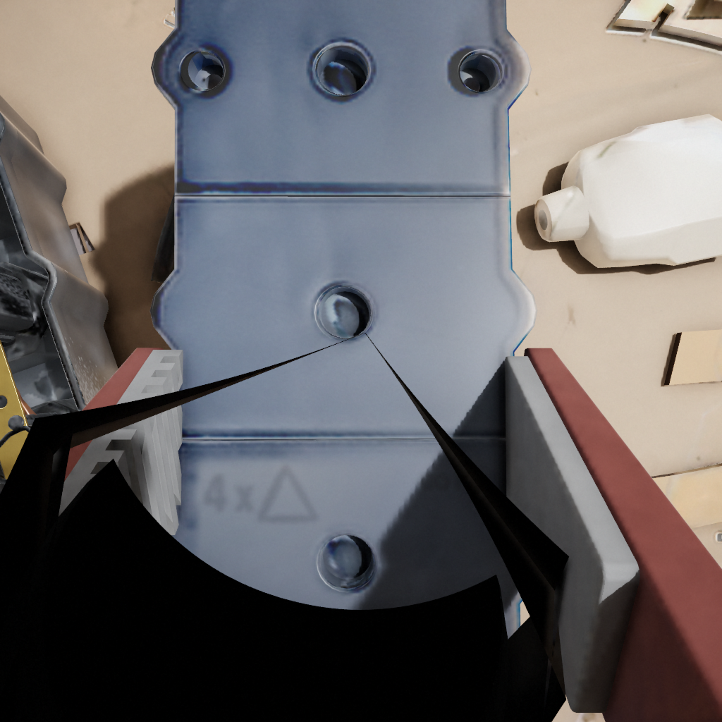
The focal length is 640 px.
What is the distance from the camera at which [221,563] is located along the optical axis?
86mm

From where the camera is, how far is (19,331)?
14.6 centimetres

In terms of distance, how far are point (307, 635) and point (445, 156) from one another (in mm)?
82

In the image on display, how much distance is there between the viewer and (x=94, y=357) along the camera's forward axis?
151mm

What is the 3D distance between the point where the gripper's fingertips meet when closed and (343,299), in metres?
0.016

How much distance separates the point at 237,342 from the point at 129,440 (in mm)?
24

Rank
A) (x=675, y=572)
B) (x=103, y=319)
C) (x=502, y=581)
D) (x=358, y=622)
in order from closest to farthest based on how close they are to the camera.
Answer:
(x=358, y=622) → (x=675, y=572) → (x=502, y=581) → (x=103, y=319)

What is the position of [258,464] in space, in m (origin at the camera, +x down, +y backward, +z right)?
(0.014, -0.087, -0.014)

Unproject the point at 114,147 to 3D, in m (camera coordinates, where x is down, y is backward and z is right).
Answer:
(-0.057, -0.171, -0.065)

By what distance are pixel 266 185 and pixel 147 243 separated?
9.3cm

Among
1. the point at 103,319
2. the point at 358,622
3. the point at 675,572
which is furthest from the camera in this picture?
the point at 103,319

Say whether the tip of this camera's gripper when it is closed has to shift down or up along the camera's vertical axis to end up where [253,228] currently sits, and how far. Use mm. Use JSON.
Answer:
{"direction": "up", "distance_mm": 25}

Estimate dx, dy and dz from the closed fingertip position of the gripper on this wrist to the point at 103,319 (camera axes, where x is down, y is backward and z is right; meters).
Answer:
(-0.018, -0.074, -0.064)

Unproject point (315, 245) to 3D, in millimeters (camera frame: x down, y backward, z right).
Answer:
(-16, -88, -6)

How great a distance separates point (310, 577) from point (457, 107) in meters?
0.067

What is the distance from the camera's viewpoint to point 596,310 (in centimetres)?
17.7

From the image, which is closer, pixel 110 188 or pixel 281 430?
pixel 281 430

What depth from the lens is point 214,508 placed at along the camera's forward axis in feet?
0.284

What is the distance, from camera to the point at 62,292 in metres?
0.138

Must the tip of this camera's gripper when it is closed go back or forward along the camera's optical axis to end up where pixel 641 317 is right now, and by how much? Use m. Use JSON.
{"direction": "forward", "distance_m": 0.085}

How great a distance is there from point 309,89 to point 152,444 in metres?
0.052

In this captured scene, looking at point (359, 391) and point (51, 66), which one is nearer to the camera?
point (359, 391)

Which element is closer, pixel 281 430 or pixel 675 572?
pixel 675 572

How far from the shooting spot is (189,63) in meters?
0.090

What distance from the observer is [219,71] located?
94 millimetres

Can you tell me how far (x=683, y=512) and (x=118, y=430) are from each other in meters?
0.154

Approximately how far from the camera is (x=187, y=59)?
90 millimetres
